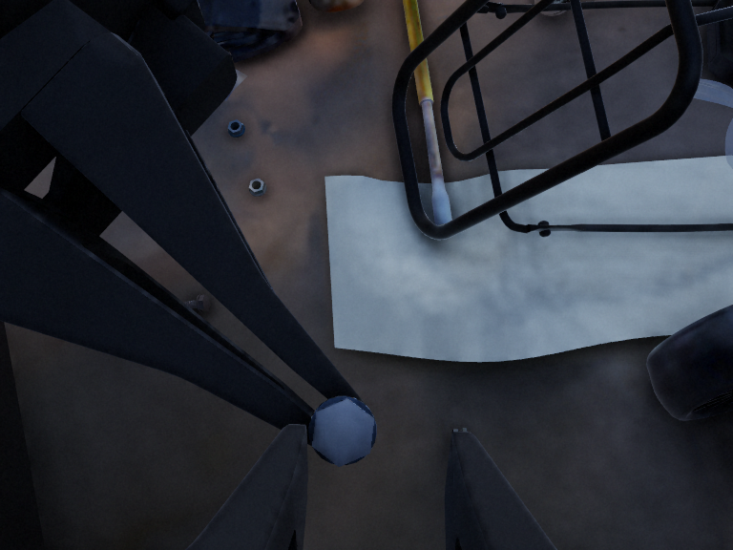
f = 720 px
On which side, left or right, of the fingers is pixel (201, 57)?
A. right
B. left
B.
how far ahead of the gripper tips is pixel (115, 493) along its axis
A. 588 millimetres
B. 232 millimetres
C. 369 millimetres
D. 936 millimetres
B.
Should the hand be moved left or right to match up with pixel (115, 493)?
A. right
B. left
B.
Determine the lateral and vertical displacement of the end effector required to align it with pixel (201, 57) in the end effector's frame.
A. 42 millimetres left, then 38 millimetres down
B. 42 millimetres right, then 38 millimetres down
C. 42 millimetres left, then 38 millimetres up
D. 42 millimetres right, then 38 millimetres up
C.
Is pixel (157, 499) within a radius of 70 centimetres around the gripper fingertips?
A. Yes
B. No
A.
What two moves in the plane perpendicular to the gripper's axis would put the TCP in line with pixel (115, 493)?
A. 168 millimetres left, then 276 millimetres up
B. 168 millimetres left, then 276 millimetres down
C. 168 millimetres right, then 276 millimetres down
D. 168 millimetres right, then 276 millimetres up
B.
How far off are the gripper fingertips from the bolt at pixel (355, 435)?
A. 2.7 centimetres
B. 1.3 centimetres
B.
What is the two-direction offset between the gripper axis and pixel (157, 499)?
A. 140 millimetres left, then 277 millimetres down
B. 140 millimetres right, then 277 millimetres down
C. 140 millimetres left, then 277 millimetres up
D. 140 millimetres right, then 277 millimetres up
A.
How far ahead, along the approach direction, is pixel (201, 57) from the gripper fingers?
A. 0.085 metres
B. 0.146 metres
A.
